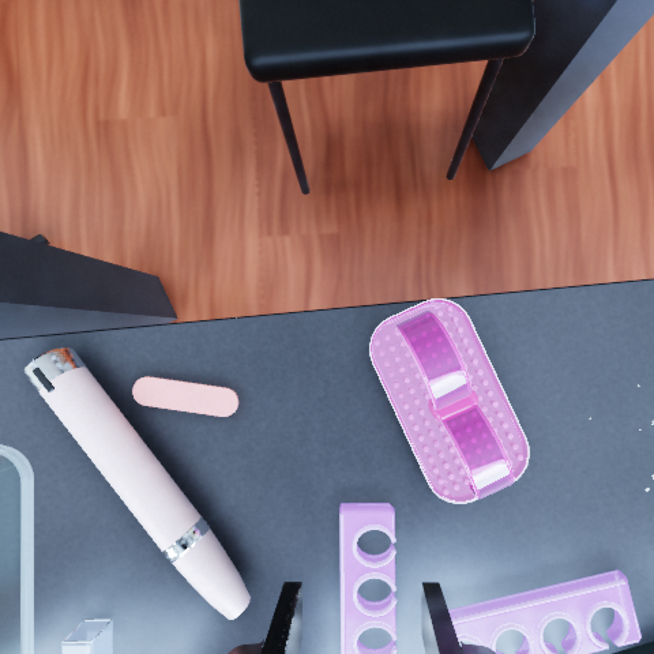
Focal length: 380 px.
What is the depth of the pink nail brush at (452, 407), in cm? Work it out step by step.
Physical size: about 7.5 cm
Edge pixels: (407, 309), (491, 493)
Size in pixels = sqrt((491 - 407)^2 + (493 - 309)^2) = 202 px
Depth = focal length * physical size / size in pixels = 380 * 7.5 / 202 = 14.1 cm
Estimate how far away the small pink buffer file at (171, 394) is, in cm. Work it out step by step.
Physical size: about 4.9 cm
Edge pixels: (133, 389), (238, 404)
Size in pixels = sqrt((238 - 133)^2 + (404 - 389)^2) = 106 px
Depth = focal length * physical size / size in pixels = 380 * 4.9 / 106 = 17.6 cm
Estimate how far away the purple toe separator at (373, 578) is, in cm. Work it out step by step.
Physical size: about 2.4 cm
Edge pixels: (340, 578), (394, 578)
Size in pixels = 394 - 340 = 54 px
Depth = focal length * physical size / size in pixels = 380 * 2.4 / 54 = 16.9 cm
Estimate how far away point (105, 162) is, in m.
0.93
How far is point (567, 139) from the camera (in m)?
0.92
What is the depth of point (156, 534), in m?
0.16
